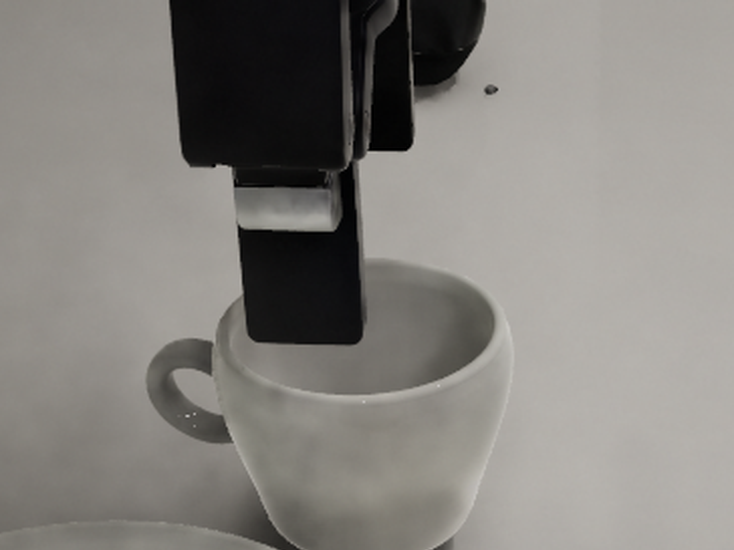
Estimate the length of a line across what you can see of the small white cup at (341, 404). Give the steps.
Actual size ~ 6.7 cm
Endpoints: (258, 491), (467, 276)
Apparent size = sqrt((467 - 258)**2 + (491 - 276)**2) = 300 px
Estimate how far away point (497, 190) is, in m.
0.620
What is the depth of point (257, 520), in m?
0.466
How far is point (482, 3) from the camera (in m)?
0.689
